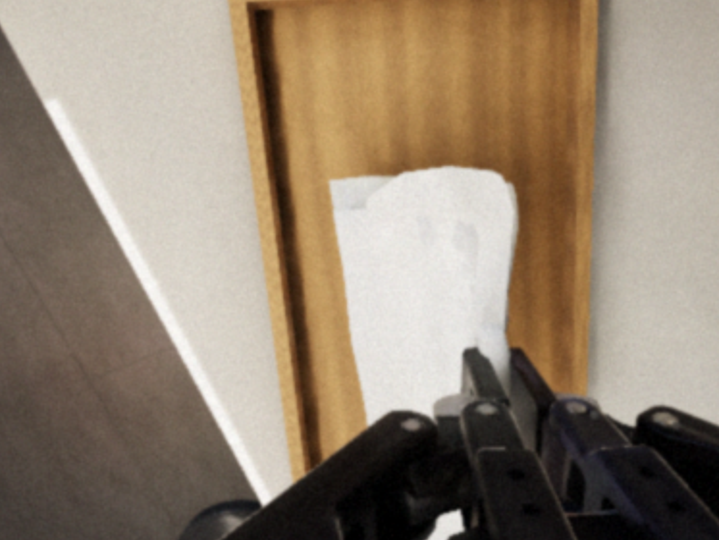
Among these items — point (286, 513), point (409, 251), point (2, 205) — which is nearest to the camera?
point (286, 513)

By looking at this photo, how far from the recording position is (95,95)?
0.913 ft

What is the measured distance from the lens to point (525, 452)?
9.7 centimetres

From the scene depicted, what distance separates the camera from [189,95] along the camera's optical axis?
0.28 metres

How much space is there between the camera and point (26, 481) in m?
1.35

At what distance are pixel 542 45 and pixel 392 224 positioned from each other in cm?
13.4

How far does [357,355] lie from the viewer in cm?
25.5

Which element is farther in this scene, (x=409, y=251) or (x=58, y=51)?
(x=58, y=51)

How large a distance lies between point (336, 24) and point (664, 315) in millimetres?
245

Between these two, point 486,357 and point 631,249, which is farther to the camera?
point 631,249

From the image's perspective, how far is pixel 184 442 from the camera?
4.314 ft

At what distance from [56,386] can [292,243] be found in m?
1.24

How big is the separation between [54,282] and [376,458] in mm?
1307

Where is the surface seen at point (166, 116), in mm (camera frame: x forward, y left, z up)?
(280, 100, 80)

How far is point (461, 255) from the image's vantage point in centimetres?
17.3

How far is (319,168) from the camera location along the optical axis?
27.6 cm

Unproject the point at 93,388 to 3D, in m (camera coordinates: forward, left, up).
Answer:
(1.283, 0.628, -0.281)
